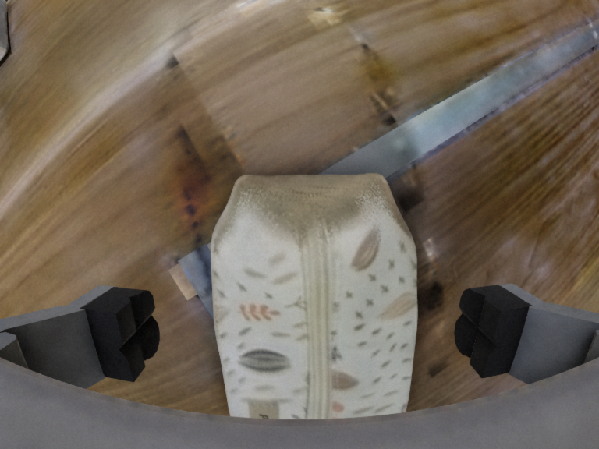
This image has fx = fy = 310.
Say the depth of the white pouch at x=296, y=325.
Approximately 0.118 m.
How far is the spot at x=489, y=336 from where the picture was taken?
Approximately 0.056 m.
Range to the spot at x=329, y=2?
Approximately 0.122 m.
